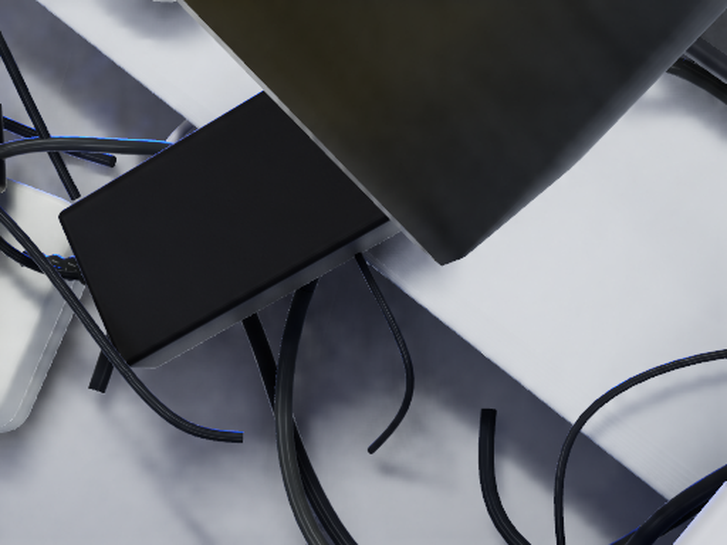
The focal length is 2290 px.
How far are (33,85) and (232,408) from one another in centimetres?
15.9

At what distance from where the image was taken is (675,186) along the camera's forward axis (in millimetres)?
775

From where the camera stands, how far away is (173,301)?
799mm

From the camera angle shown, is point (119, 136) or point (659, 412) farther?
point (119, 136)

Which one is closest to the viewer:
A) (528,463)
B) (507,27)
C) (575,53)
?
(507,27)

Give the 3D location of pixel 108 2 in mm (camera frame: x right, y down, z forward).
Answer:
(-95, -100, 849)

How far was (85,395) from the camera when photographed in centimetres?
87.5

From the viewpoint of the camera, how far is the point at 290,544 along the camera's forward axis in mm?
840

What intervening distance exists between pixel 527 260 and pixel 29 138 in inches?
7.97

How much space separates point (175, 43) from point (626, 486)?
9.03 inches

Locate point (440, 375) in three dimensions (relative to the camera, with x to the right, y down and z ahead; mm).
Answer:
(28, 38, 839)

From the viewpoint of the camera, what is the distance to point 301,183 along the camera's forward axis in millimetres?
782

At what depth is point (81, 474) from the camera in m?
0.868

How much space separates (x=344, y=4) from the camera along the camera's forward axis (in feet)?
1.545

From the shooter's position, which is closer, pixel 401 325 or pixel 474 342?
pixel 474 342

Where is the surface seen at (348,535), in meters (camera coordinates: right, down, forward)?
(-0.005, 0.095, 0.827)

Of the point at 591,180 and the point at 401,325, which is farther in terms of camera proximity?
the point at 401,325

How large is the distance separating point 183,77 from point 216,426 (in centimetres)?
13.2

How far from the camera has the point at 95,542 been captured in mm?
860

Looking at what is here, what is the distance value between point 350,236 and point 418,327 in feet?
0.270

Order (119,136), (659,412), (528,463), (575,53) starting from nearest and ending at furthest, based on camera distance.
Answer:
(575,53) < (659,412) < (528,463) < (119,136)

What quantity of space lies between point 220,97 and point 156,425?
0.129 metres

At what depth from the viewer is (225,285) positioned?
0.791 metres
